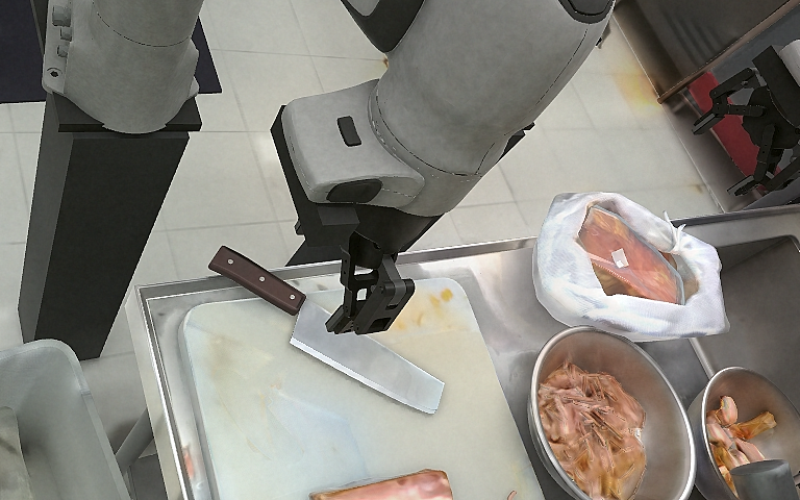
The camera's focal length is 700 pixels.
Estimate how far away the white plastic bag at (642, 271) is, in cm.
109.4
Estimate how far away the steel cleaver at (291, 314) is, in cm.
83.2
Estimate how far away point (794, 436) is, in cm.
108.3
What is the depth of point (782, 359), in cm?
157.8
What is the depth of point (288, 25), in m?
2.314
